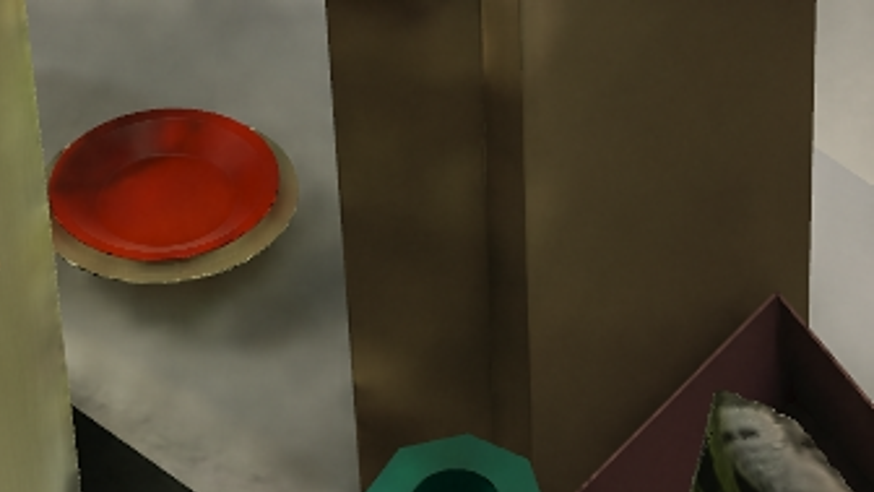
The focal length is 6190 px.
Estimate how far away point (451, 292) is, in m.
4.439
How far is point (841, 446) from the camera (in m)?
4.636
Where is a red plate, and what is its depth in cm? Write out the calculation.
Position in the image: (183, 160)
Opposite edges: (50, 184), (278, 184)
Apparent span = 278 - 50 = 228 px
Physical span: about 17.9 cm
Depth = focal length * physical span / apparent span = 6190 * 17.9 / 228 = 486.0 cm
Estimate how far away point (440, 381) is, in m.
4.516
